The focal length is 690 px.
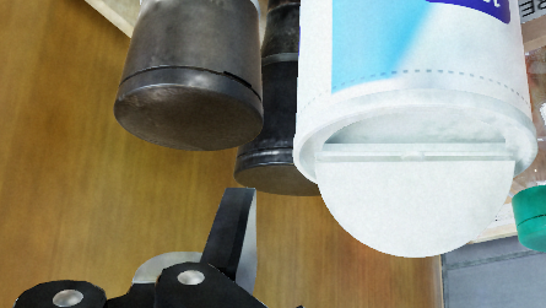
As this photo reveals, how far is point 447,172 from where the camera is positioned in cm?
21.9

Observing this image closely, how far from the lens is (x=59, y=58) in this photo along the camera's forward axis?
1.020ft

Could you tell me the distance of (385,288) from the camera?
44.6 cm

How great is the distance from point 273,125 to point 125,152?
71 millimetres

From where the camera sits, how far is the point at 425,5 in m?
0.200

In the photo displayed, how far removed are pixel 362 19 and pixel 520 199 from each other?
13.1cm

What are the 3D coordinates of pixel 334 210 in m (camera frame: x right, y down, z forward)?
(0.020, 0.018, 0.223)

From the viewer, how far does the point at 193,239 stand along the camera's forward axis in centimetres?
34.0

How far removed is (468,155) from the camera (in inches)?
8.63

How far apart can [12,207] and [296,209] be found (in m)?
0.170

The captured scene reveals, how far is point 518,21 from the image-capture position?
219 mm

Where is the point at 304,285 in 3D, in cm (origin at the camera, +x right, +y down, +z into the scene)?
(1.8, 7.4, 39.0)

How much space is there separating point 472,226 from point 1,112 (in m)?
0.190

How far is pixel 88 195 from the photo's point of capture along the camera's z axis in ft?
0.997

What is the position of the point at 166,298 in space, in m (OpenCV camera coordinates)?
(-0.017, 0.023, 0.110)

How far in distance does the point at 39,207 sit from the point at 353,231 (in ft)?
0.447

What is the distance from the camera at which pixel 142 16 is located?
274mm
